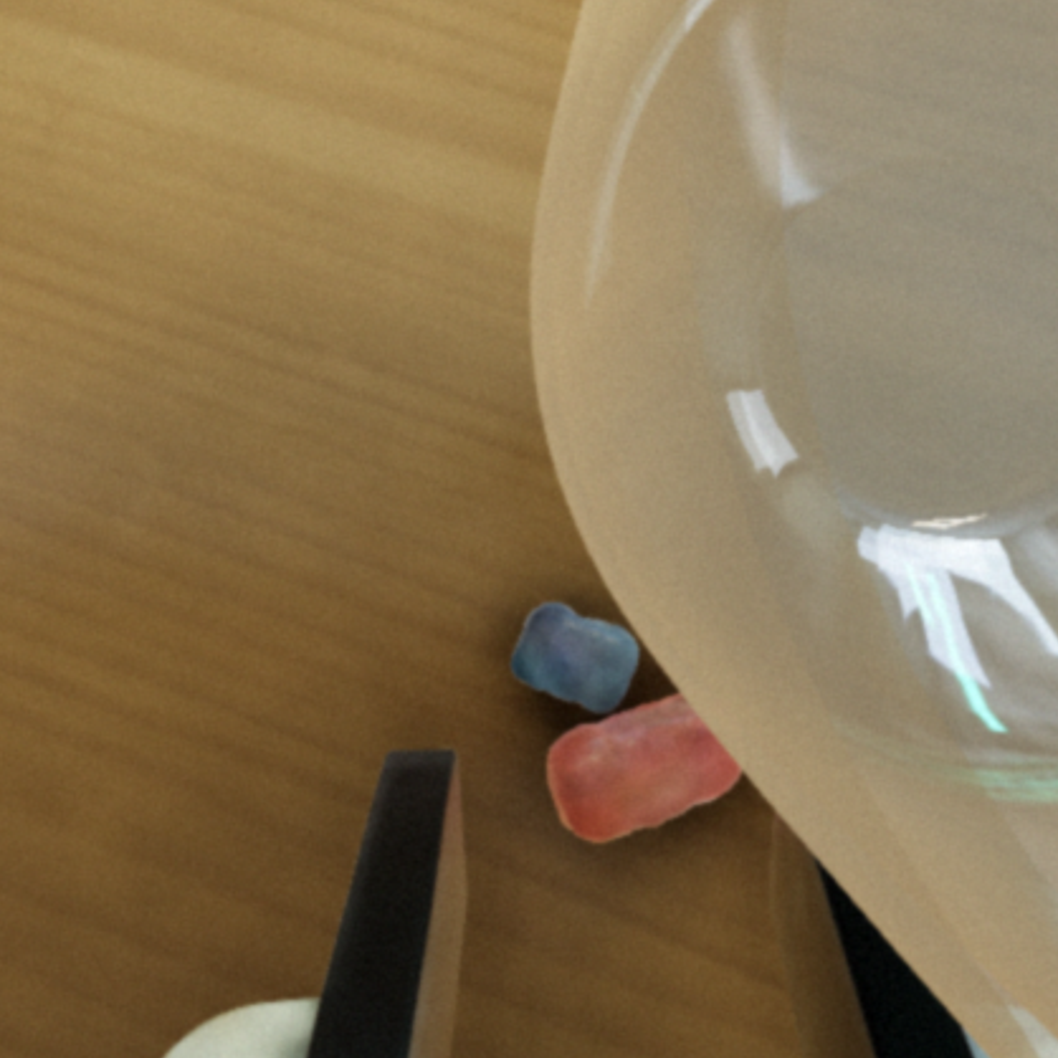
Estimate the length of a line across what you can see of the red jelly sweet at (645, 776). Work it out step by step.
Real span ≈ 1.3 cm
Endpoints: (624, 711), (660, 824)
Apparent span = sqrt((660 - 624)^2 + (824 - 711)^2) = 119 px
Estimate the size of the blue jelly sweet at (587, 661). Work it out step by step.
Real span ≈ 1.5 cm
Endpoints: (520, 635), (630, 678)
Apparent span = sqrt((630 - 520)^2 + (678 - 635)^2) = 118 px
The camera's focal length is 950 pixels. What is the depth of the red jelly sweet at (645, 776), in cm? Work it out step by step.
Depth = focal length * real span / apparent span = 950 * 1.3 / 119 = 10.4 cm
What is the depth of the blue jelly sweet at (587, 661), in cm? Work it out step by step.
Depth = focal length * real span / apparent span = 950 * 1.5 / 118 = 12.1 cm
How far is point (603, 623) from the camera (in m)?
0.121
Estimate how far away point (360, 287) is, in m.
0.124
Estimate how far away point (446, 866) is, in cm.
8.7
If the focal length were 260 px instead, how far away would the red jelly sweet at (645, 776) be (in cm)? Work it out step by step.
Depth = focal length * real span / apparent span = 260 * 1.3 / 119 = 2.8 cm
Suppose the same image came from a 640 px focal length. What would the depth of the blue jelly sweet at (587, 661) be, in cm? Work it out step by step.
Depth = focal length * real span / apparent span = 640 * 1.5 / 118 = 8.1 cm
